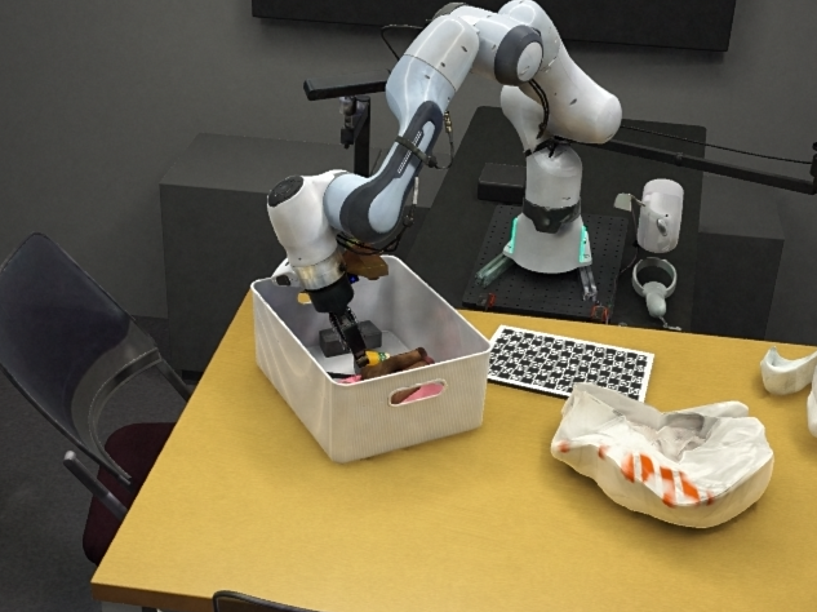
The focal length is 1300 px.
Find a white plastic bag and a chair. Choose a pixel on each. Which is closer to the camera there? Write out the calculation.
White plastic bag: pixel (651, 449), depth ≈ 200.6 cm
Chair: pixel (54, 345), depth ≈ 234.8 cm
Depths: 200.6 < 234.8
Answer: white plastic bag
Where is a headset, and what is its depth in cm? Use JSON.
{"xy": [660, 234], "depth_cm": 257.4}
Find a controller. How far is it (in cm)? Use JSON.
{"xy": [656, 291], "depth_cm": 265.0}
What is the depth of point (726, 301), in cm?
372.5
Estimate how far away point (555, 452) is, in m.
2.057
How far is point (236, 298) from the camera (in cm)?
396.8
